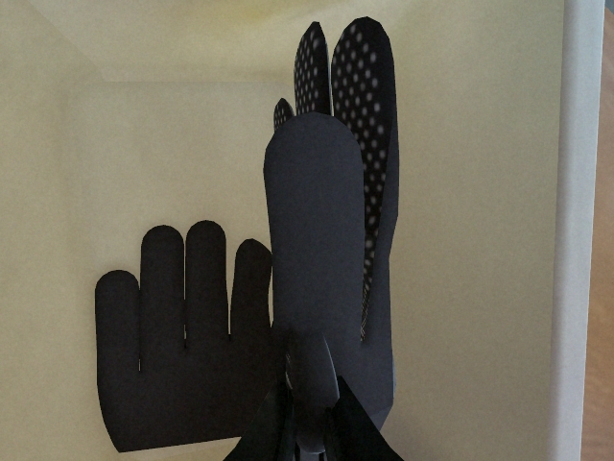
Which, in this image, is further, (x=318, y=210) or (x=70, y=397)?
(x=70, y=397)

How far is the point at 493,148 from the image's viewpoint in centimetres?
9.5

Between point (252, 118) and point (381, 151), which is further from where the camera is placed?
point (252, 118)

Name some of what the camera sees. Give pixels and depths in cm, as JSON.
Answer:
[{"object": "dark work glove", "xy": [337, 214], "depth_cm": 7.8}, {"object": "black knit glove", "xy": [182, 400], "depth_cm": 20.5}]

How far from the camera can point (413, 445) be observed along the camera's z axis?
147 millimetres

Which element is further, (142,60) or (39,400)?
(142,60)

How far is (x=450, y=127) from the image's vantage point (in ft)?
0.36

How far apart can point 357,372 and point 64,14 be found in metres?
0.17

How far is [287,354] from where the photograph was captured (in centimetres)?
8.2

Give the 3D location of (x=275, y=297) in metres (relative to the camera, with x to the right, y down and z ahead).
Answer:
(-0.007, 0.015, 0.080)

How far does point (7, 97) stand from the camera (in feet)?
0.47

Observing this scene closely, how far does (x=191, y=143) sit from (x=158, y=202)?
0.04 m

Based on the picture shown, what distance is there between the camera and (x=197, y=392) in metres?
0.20

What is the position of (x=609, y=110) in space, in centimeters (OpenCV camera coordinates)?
(23.2, -9.1, 26.8)

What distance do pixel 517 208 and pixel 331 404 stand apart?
6.7 cm

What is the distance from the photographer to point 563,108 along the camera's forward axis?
77 mm

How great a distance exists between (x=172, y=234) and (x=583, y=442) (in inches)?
14.75

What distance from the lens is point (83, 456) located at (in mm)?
178
